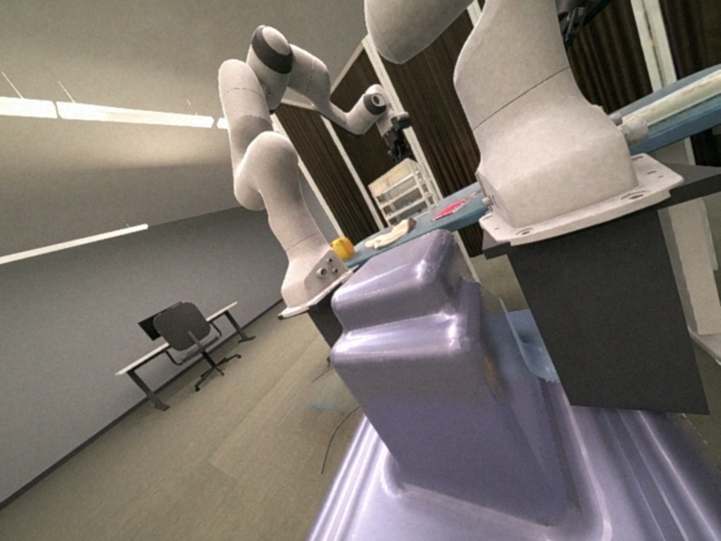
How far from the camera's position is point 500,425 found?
0.847 ft

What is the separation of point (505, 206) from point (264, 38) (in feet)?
2.277

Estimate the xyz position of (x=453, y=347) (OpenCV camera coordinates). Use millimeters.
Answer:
(105, 86, 243)

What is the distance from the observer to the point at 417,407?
30.7 cm

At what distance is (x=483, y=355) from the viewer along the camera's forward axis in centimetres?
24.6

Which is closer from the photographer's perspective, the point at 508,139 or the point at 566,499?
the point at 508,139

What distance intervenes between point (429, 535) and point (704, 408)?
0.421 m

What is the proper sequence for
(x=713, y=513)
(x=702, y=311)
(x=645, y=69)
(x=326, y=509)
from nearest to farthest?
(x=713, y=513) < (x=326, y=509) < (x=702, y=311) < (x=645, y=69)

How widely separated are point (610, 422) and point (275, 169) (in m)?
0.753

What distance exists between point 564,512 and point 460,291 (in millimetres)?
312

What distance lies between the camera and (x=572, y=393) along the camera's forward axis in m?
0.362

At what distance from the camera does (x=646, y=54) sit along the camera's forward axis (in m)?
0.736

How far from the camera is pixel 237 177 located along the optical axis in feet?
1.788

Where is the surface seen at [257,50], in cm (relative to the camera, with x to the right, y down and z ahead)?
(-25.7, -55.0, 54.0)

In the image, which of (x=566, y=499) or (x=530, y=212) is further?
(x=566, y=499)

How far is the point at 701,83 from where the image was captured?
1.190 ft

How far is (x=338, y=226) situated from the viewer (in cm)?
139.2
